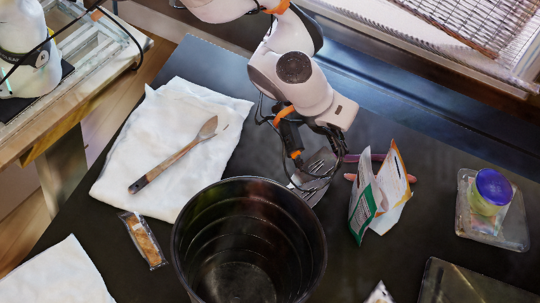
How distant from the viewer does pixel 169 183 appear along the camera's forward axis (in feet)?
5.05

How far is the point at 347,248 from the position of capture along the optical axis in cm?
152.5

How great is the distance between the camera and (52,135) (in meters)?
1.63

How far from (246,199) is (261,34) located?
133.1 cm

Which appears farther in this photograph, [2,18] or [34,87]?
[34,87]

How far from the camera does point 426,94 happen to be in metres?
2.22

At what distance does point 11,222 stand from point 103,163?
86.7 centimetres

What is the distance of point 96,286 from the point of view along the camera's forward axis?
1.37 m

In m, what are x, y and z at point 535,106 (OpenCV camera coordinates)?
(0.885, -0.149, 2.263)

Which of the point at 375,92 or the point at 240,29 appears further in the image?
the point at 240,29

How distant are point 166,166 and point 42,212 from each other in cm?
92.3

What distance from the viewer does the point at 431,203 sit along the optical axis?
5.312 ft

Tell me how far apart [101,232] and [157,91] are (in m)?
0.39

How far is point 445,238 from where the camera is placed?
61.94 inches

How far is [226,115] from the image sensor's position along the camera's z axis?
1628mm

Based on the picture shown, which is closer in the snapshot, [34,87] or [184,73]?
[34,87]

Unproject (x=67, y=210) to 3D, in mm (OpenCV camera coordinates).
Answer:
(-438, 127, 1482)
